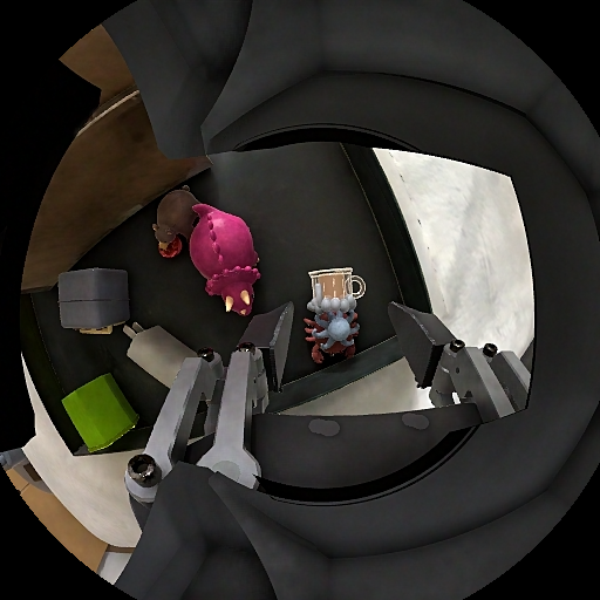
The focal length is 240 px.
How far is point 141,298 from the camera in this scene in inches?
5.70

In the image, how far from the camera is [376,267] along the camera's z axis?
0.165 meters

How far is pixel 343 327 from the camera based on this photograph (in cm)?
13.6

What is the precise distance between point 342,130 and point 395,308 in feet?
0.380

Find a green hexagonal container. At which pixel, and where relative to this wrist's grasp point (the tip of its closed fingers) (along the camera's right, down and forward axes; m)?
(102, 400), offset (-0.163, 0.067, -0.021)

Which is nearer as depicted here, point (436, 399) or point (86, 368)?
point (436, 399)

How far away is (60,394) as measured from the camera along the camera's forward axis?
13.0 centimetres

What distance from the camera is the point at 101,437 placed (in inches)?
3.93

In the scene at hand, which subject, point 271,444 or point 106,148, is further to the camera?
point 106,148

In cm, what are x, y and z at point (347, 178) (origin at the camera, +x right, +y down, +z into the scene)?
(3.5, -9.0, 15.7)

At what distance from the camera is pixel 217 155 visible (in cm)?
14.4

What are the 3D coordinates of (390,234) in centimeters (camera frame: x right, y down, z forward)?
(6.3, -4.5, 15.1)

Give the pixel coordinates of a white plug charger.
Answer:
[168, 363]

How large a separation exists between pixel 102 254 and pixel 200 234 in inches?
4.14

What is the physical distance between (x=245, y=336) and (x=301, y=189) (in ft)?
0.385

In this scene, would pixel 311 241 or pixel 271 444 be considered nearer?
pixel 271 444

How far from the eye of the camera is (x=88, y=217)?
0.100m

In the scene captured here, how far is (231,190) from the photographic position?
0.485 ft

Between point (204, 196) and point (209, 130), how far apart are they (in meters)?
0.159
